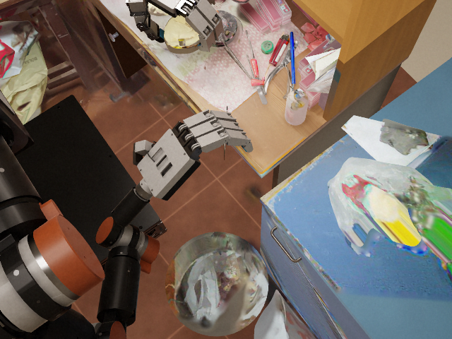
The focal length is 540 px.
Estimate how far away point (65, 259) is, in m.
0.761
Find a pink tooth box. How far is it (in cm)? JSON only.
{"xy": [269, 8], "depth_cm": 132.4}
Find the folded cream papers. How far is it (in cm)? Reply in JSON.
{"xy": [321, 66], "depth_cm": 122.0}
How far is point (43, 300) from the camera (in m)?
0.758
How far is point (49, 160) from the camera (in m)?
1.655
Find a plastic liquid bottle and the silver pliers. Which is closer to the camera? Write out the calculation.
Plastic liquid bottle: pixel (301, 106), depth ≈ 116.4 cm
Silver pliers: pixel (287, 57), depth ≈ 130.4 cm
Comparison: 116.4 < 130.4
Closer: plastic liquid bottle
